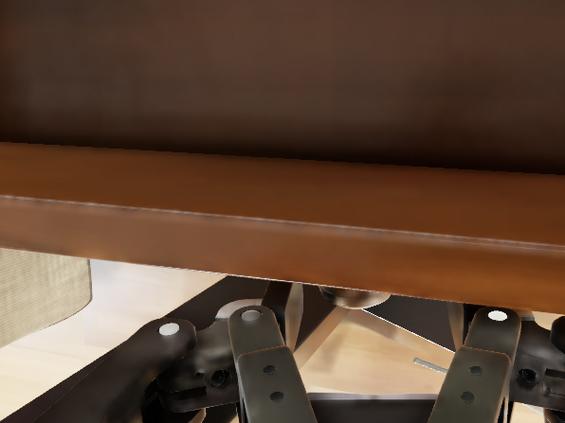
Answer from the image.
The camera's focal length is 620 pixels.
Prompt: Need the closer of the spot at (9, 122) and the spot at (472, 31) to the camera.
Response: The spot at (472, 31) is the nearer one.

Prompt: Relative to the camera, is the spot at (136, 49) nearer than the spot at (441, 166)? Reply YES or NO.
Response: NO.

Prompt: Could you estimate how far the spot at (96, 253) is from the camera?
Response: Approximately 185 mm.

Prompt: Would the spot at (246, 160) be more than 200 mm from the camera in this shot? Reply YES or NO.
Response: YES.

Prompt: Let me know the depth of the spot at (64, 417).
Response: It's about 130 mm away.

